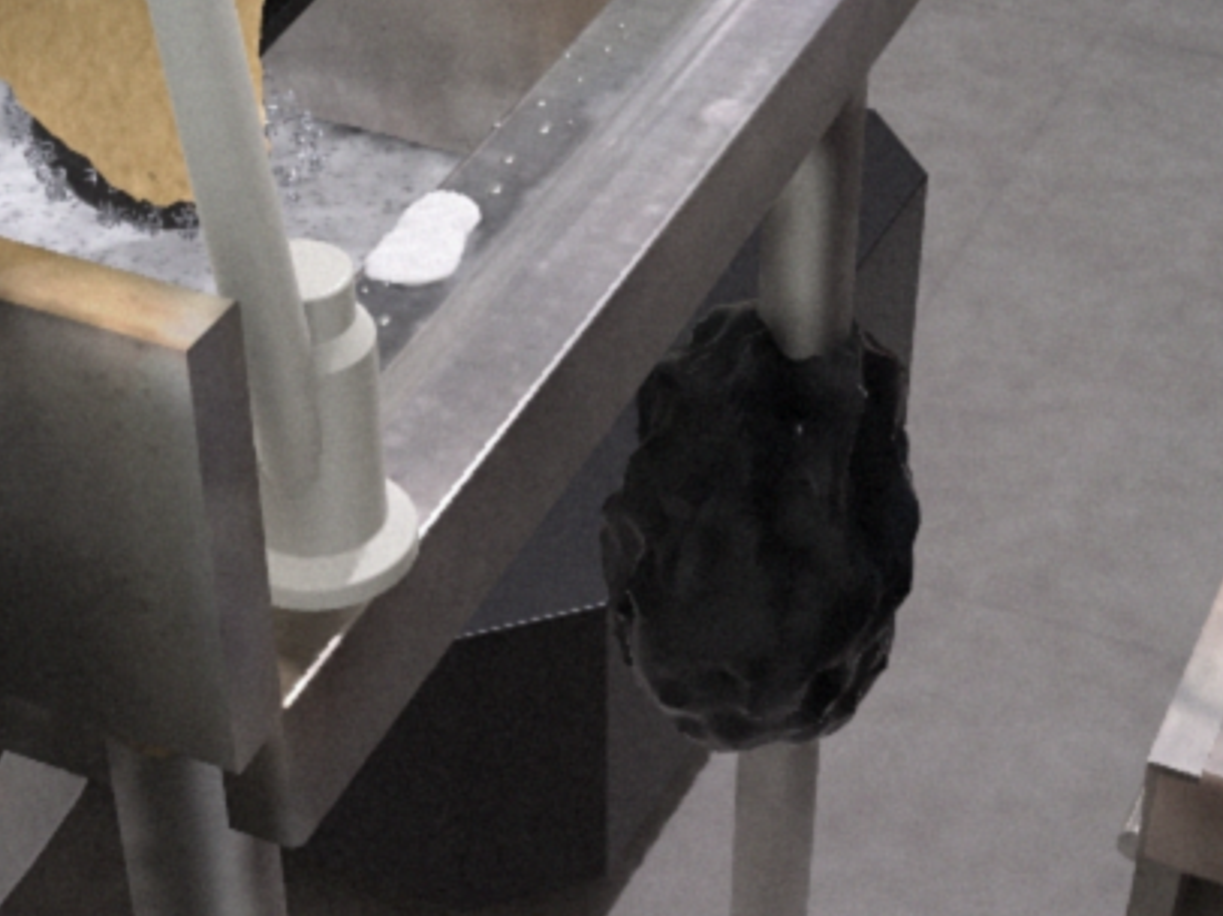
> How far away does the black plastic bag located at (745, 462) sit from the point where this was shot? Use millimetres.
About 1013 mm.
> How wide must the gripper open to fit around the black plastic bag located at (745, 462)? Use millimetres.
About 128 mm.
